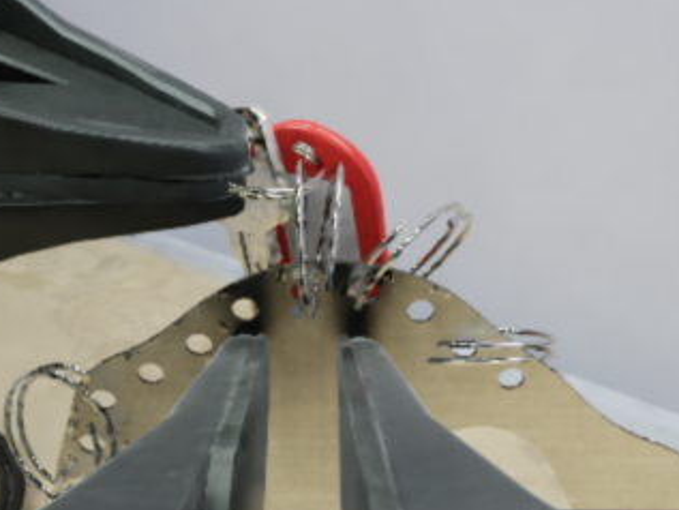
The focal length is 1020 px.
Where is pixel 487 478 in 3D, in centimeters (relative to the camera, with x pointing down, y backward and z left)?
(2.0, -9.1, -1.3)

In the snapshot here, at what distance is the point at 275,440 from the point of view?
16.4 centimetres

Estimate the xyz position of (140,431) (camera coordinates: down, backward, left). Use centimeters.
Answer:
(2.9, -16.3, 3.2)

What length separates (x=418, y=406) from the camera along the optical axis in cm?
11.2

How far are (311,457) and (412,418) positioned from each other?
62mm

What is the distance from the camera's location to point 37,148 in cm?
13.1

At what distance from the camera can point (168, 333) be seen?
0.153 meters

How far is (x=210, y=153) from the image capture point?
0.441ft

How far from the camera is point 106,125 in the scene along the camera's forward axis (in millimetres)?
133

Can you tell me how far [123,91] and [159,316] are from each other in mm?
532

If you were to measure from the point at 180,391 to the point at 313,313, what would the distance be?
3.1cm

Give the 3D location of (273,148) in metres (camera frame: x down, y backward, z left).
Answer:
(-0.015, -0.148, 0.010)

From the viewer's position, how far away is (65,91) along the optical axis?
14.8cm

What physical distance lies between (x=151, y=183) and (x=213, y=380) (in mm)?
30

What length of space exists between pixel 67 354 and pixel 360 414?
1.824ft

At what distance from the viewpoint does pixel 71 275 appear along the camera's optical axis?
711 mm

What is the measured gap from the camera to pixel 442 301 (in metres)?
0.151

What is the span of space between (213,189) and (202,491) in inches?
2.18
